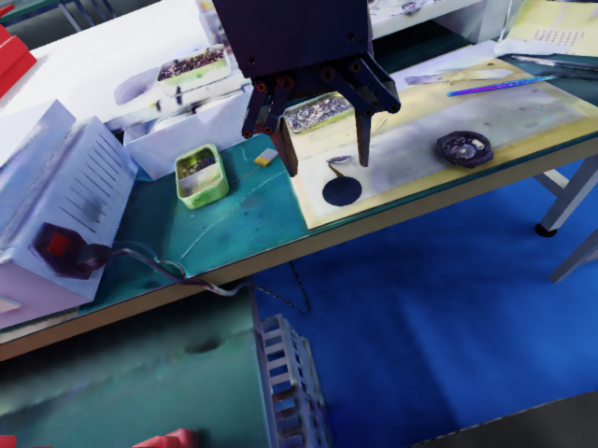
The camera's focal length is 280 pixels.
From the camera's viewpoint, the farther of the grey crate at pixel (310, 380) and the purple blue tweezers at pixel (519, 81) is the grey crate.
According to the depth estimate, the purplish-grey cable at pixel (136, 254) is 28.4 cm from the camera.
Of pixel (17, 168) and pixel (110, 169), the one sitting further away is pixel (110, 169).
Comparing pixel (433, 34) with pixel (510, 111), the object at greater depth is pixel (433, 34).
